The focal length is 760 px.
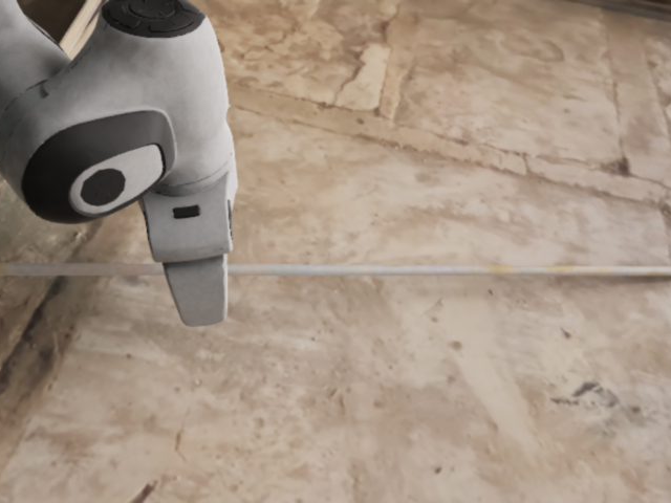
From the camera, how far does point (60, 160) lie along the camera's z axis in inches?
19.18

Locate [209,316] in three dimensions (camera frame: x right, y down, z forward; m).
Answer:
(-0.106, 0.055, 0.633)

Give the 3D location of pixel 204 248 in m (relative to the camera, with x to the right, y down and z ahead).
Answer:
(-0.102, -0.002, 0.586)

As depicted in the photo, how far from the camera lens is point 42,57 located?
53.5 centimetres

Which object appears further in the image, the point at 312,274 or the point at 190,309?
the point at 312,274

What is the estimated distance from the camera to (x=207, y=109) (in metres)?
0.550

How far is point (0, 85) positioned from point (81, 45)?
0.550 meters

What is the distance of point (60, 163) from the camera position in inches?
19.20

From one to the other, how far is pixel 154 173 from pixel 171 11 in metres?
0.113

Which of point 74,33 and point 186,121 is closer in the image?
point 186,121

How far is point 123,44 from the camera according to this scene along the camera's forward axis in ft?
1.626

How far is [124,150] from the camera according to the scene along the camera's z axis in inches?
19.80

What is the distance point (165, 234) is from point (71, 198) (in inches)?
3.68

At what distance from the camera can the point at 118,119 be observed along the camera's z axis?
0.504 metres

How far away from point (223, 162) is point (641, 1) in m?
1.153

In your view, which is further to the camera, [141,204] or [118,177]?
[141,204]

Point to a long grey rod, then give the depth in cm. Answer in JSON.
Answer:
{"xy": [485, 269], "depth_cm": 82.7}

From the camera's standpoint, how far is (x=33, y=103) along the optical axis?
0.499 m
